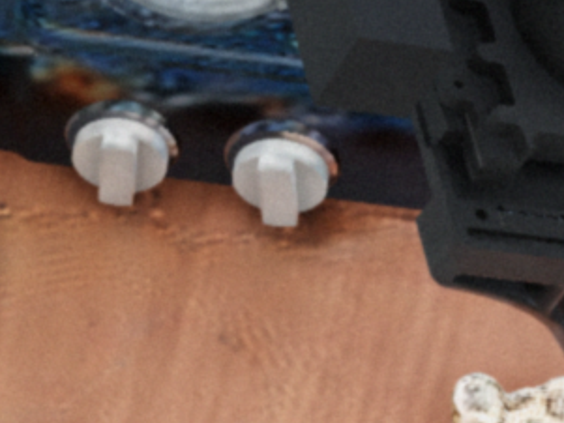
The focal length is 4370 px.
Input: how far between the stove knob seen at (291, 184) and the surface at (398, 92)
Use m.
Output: 0.26 m.
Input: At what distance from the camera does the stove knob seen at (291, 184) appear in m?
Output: 1.29 m.
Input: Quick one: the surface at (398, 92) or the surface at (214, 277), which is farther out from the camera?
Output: The surface at (214, 277).
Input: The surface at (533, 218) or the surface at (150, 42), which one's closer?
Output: The surface at (533, 218).
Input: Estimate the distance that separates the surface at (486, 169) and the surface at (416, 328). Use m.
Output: 0.23 m.
